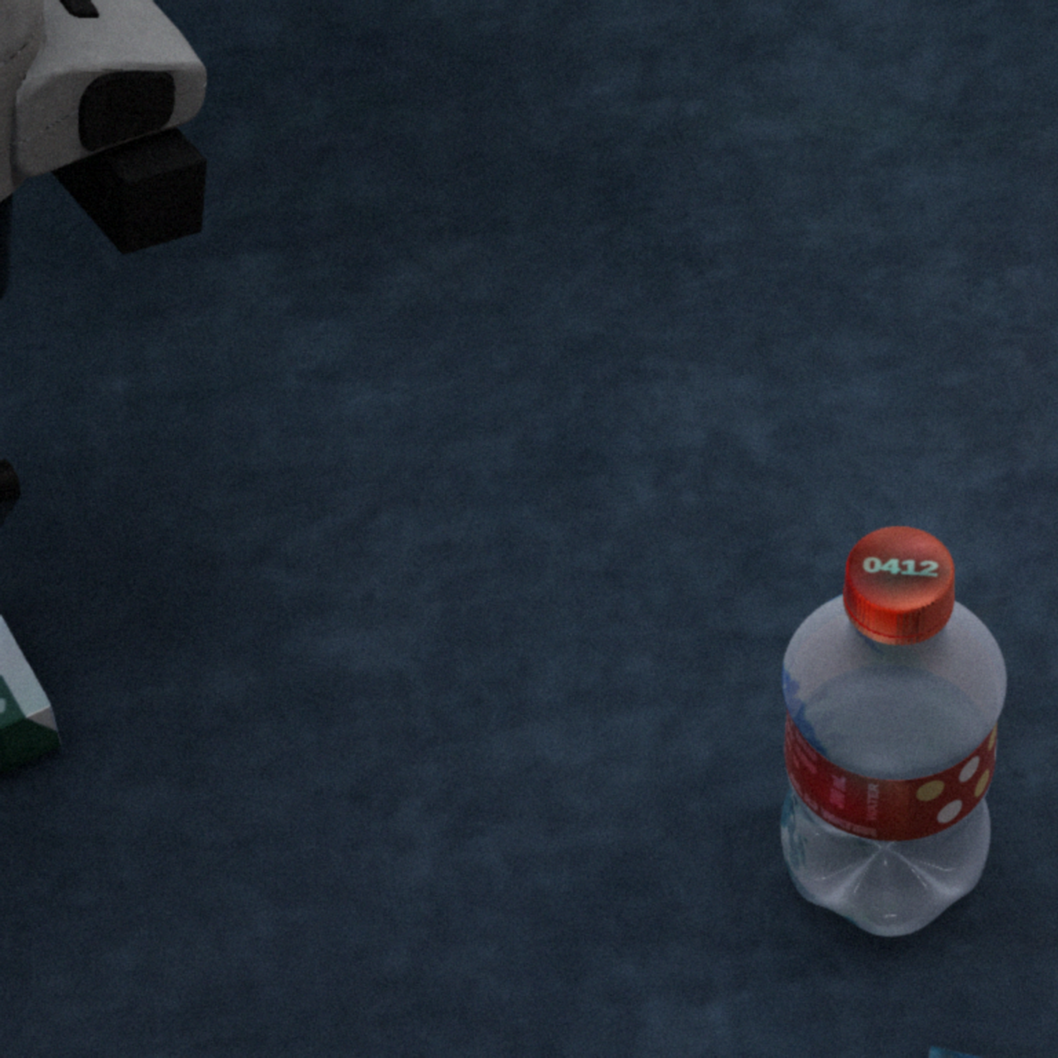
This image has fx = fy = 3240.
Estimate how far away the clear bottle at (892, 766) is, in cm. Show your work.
True size ≈ 6.0 cm
Edges: (785, 760), (993, 773)
Size in the image = √((993 − 785)² + (773 − 760)²) = 208 px
Depth = focal length × true size / size in the image = 3240 × 6.0 / 208 = 93.5 cm
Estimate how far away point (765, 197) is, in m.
1.167
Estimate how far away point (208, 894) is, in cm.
99.2
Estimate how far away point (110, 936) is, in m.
0.983
